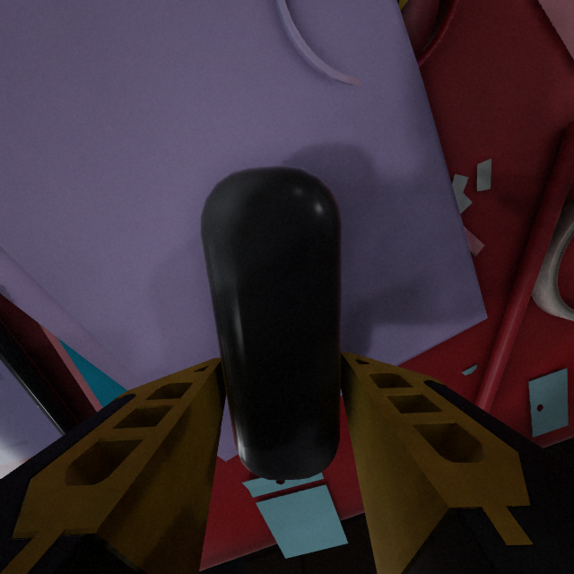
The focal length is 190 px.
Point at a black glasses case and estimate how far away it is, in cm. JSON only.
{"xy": [289, 219], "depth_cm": 5.4}
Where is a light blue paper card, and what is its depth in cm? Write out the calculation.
Location: (308, 524)
Edge pixels: (271, 530), (337, 513)
Apparent size = √((337 - 271)² + (530 - 513)²) = 68 px
Physical size ≈ 6.3 cm
Depth = focal length × physical size / apparent size = 190 × 6.3 / 68 = 17.6 cm
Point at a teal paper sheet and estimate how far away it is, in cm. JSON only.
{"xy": [110, 388], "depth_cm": 12.4}
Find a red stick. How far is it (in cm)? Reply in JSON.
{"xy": [533, 247], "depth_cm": 10.9}
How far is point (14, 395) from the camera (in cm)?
11.0
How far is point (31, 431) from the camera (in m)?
0.117
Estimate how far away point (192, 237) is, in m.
0.100
